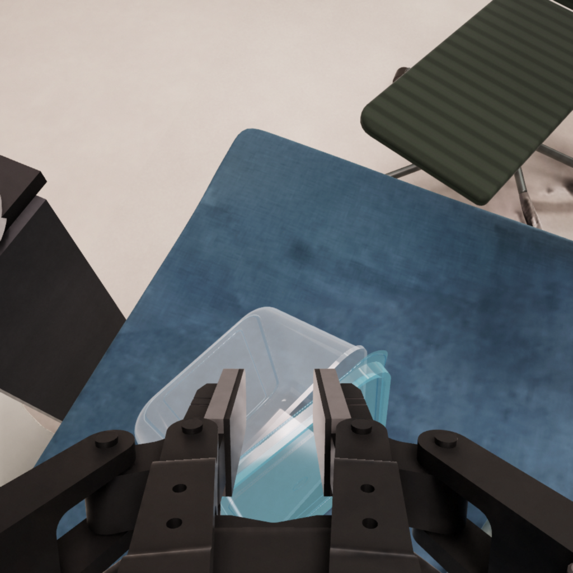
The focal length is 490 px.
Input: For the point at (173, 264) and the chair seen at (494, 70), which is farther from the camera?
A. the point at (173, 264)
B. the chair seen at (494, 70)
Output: B
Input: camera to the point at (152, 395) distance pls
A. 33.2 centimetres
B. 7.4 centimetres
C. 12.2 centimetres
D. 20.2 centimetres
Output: A
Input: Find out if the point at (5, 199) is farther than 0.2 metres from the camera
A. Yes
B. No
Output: A
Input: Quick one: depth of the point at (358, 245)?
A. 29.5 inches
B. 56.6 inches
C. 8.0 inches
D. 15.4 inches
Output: D
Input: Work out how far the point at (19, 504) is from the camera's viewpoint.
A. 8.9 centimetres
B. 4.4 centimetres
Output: A
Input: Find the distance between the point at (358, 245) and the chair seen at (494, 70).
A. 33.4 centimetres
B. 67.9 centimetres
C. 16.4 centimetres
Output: B
